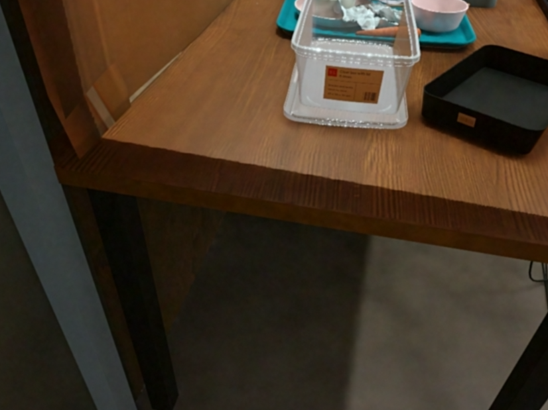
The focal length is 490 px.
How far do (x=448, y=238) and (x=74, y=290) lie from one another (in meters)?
0.55

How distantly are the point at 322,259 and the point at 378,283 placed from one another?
19.2cm

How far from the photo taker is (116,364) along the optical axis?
92.7 centimetres

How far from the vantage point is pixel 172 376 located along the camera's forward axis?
1125mm

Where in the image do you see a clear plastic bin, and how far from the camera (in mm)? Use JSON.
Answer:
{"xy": [350, 59], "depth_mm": 689}

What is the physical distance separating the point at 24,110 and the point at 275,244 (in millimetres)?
1101

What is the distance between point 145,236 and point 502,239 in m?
0.77

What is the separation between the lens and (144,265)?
2.862 ft

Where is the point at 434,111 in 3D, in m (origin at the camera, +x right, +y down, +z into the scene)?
(0.246, -0.143, 0.739)

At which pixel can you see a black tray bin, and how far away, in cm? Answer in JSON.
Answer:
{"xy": [522, 95], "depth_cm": 82.3}

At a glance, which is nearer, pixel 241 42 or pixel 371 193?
pixel 371 193

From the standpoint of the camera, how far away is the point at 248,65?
0.90 metres

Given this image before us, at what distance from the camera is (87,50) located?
65.9 centimetres

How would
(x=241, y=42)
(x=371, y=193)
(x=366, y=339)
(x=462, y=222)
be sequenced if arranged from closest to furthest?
(x=462, y=222), (x=371, y=193), (x=241, y=42), (x=366, y=339)

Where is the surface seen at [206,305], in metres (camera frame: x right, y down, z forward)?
(-0.195, 0.293, 1.410)

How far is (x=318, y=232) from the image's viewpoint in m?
1.66

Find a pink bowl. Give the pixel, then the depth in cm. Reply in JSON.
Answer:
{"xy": [442, 15], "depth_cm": 99.8}

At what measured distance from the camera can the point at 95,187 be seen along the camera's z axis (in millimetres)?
653

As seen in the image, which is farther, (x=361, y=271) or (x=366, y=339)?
(x=361, y=271)

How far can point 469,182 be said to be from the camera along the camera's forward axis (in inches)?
24.96
